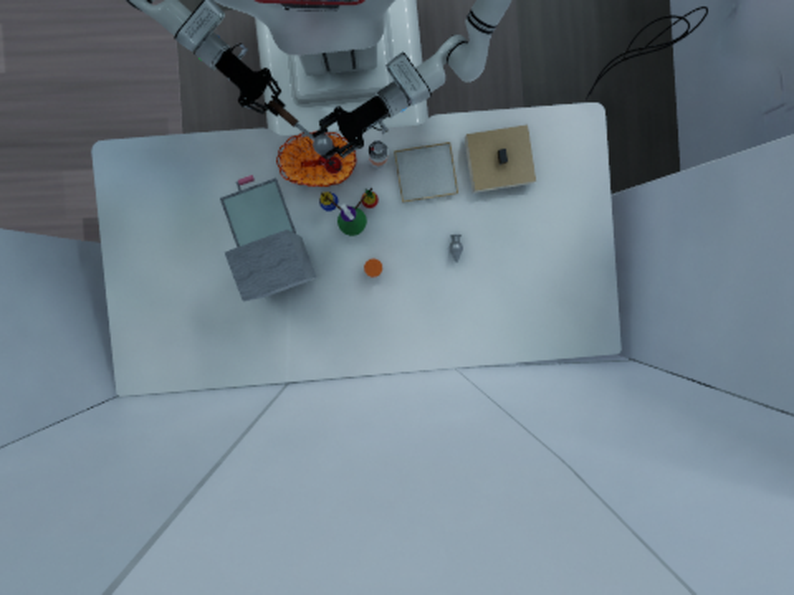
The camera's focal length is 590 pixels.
The segment joining the shallow square tray at (435, 164) and the grey box at (282, 257) has a length of 0.4 m.
Measured in 3D, the distance from the orange basket at (291, 171) to the tan square box at (485, 154) is 0.4 m.
For the shallow square tray at (435, 164) versus the grey box at (282, 257), the deeper object is the shallow square tray.
